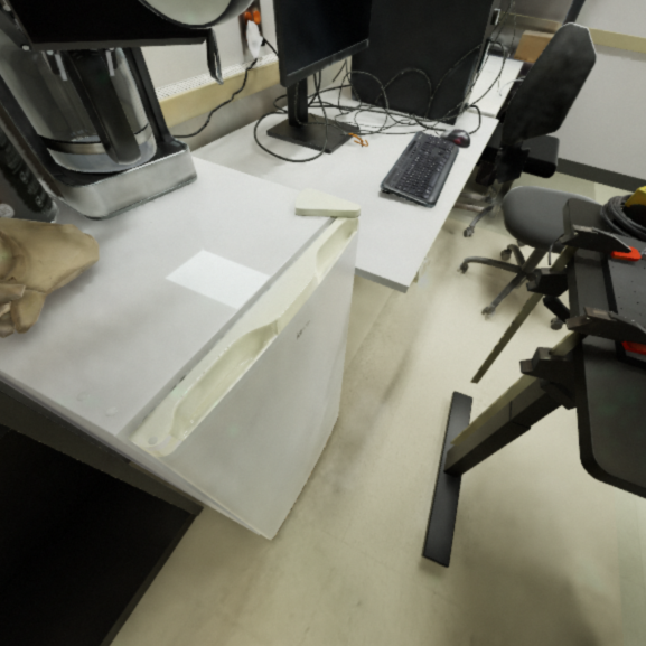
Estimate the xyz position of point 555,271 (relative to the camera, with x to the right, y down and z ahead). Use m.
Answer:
(0.417, -0.080, 0.521)

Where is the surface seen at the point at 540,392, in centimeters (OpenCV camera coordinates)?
(44.4, 15.1, 56.4)

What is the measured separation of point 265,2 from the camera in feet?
3.727

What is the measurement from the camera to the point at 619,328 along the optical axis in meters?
0.337

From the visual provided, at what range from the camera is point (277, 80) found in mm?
1190

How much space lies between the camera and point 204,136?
1076 mm

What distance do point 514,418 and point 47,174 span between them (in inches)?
36.60

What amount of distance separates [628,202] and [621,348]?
14.27 inches

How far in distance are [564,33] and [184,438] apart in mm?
1875

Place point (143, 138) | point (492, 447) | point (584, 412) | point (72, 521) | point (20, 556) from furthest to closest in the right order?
1. point (72, 521)
2. point (20, 556)
3. point (492, 447)
4. point (143, 138)
5. point (584, 412)

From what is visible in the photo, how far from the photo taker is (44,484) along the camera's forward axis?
2.601 feet

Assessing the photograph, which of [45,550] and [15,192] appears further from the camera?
[45,550]

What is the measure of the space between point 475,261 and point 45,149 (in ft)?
5.687

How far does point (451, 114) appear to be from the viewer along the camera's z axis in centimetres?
127.9

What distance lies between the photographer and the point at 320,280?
1.541 feet

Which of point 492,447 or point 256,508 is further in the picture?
point 492,447

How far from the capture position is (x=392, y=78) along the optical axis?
1317 mm
